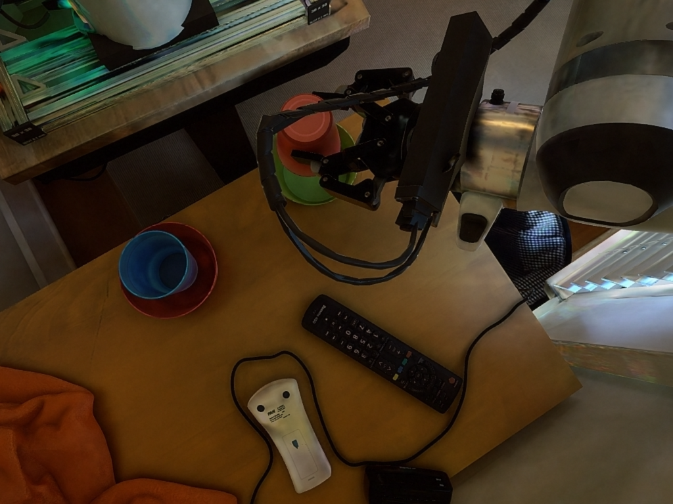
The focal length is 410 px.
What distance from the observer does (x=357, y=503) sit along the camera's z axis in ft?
1.68

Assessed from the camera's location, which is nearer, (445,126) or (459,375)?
(445,126)

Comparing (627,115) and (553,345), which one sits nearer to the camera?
(627,115)

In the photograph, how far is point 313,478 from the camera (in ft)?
1.61

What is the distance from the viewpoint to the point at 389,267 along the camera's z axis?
0.25 m

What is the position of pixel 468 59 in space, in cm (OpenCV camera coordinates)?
(9.2, -13.5, 28.8)

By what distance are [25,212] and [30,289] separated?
0.28 m

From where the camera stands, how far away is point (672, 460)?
1.231 ft

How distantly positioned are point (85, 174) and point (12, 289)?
1.593 ft

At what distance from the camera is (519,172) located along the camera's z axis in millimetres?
316

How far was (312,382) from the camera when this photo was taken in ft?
1.73

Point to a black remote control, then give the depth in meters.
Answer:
(367, 340), 0.522 meters

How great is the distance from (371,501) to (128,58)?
0.66 m

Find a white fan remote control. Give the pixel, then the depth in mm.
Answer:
[282,401], 491 mm

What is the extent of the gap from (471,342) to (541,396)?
0.371ft

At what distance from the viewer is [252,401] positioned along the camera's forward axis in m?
0.49

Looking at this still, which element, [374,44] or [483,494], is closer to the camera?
[483,494]

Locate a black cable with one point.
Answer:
(341, 459)

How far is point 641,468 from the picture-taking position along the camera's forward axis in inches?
15.24

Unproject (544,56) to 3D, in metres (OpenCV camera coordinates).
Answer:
(0.735, -0.691, 1.454)
